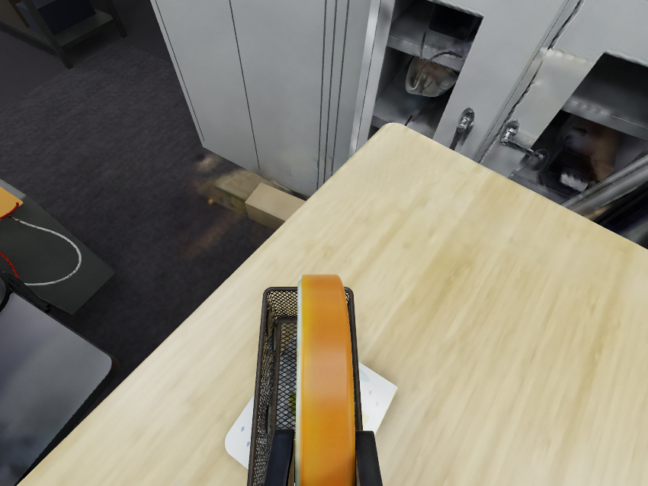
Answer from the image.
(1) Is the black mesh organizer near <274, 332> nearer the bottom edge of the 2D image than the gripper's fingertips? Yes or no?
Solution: No
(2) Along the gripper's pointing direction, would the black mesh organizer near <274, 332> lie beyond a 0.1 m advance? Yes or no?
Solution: Yes
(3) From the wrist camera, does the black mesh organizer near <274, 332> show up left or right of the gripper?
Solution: left
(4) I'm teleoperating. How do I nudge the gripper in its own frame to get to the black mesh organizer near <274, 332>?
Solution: Left 0.039 m, down 0.011 m, forward 0.119 m
